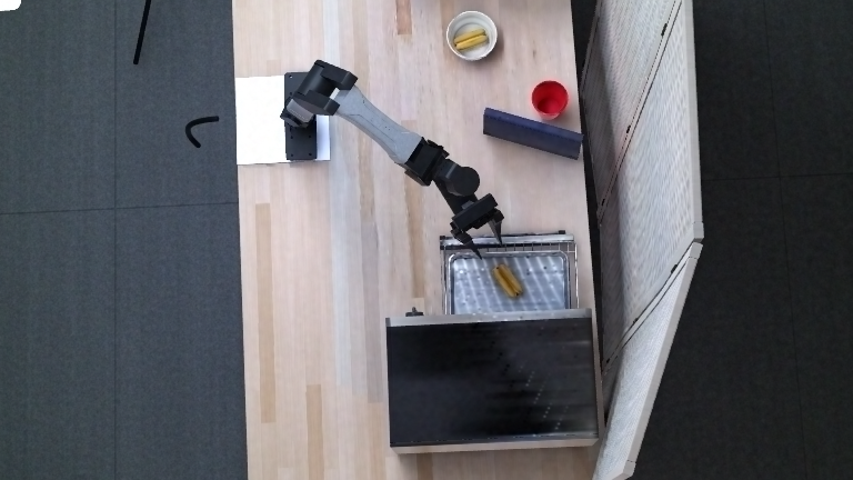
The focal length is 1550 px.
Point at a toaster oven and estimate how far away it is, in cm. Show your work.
Position in the image: (485, 373)
Edge pixels: (386, 346), (592, 337)
Apparent span = √((592 - 386)² + (346 - 337)²) = 206 px
True span ≈ 41.3 cm
Depth = focal length × true span / apparent span = 1550 × 41.3 / 206 = 310.8 cm
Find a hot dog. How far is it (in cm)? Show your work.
Position in the image: (504, 275)
Edge pixels: (496, 266), (518, 295)
Apparent span = √((518 - 496)² + (295 - 266)²) = 36 px
True span ≈ 7.5 cm
Depth = focal length × true span / apparent span = 1550 × 7.5 / 36 = 322.9 cm
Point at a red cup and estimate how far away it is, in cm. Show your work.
Position in the image: (553, 93)
Edge pixels: (536, 111), (562, 85)
Apparent span = √((562 - 536)² + (111 - 85)²) = 37 px
True span ≈ 8.1 cm
Depth = focal length × true span / apparent span = 1550 × 8.1 / 37 = 339.3 cm
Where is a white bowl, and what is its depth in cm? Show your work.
Position in the image: (459, 27)
Edge pixels: (454, 17), (489, 53)
Apparent span = √((489 - 454)² + (53 - 17)²) = 50 px
True span ≈ 11.4 cm
Depth = focal length × true span / apparent span = 1550 × 11.4 / 50 = 353.4 cm
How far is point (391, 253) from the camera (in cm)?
338.3
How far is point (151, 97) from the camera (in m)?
4.29
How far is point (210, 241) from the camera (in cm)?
420.4
